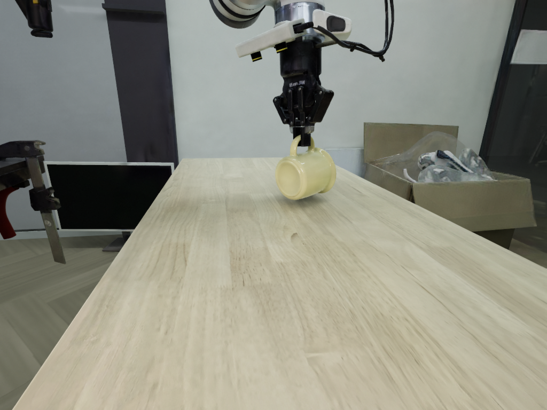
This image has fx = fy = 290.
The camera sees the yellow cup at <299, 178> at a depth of 0.54 m.
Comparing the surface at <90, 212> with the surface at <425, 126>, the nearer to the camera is the surface at <90, 212>.
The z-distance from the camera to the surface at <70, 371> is 0.20 m.
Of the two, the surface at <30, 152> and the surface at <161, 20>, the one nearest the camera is the surface at <30, 152>.
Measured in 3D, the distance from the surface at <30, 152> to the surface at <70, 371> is 0.51 m.
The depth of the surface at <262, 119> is 1.99 m.
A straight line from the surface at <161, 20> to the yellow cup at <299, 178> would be 1.71 m long.
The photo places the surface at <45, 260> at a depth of 1.71 m.
